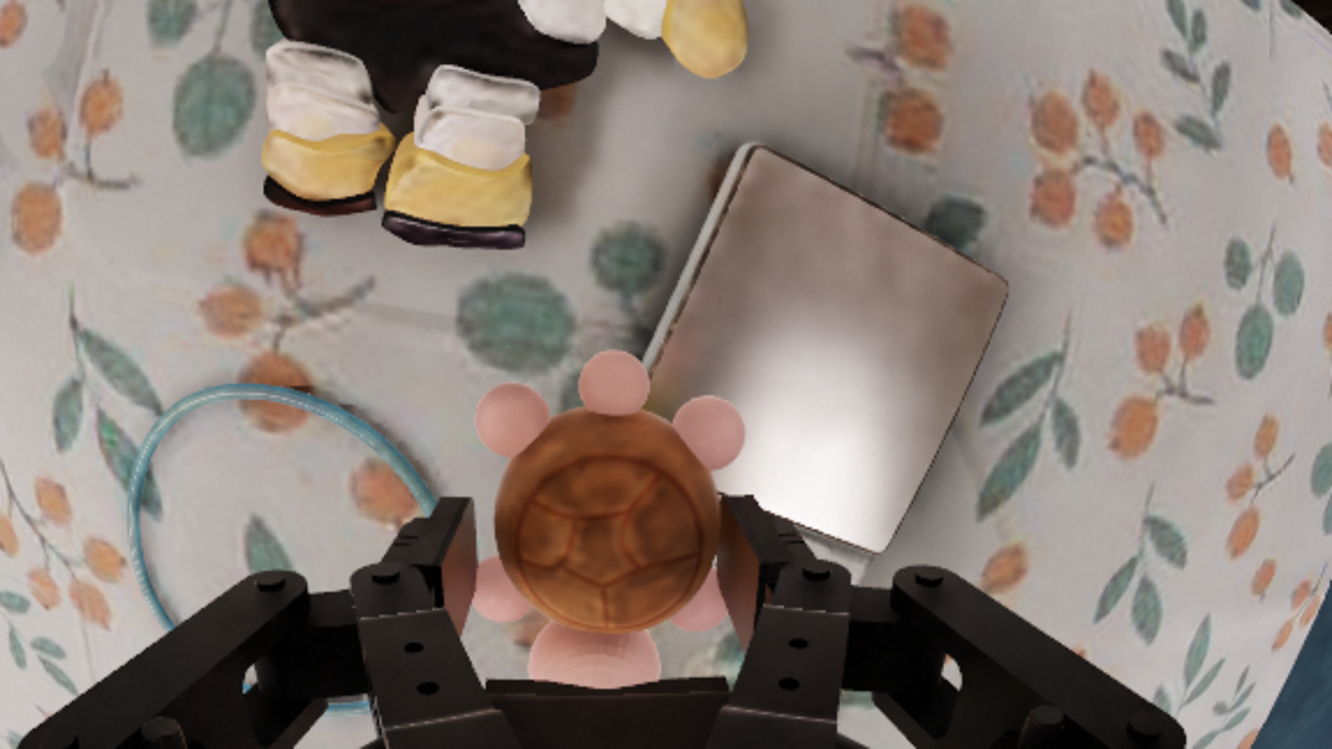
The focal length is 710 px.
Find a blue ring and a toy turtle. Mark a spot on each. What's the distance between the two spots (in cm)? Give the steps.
Blue ring: pixel (417, 491), depth ~ 21.6 cm
Toy turtle: pixel (625, 472), depth ~ 13.4 cm
Gap across the image ~ 6.6 cm
Depth gap = 21.6 - 13.4 = 8.2 cm
Straight-line distance = sqrt(gap across the image**2 + depth gap**2) = sqrt(6.6**2 + 8.2**2) = 10.5 cm
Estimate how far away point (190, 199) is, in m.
0.208
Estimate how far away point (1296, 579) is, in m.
0.240
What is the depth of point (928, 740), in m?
0.087
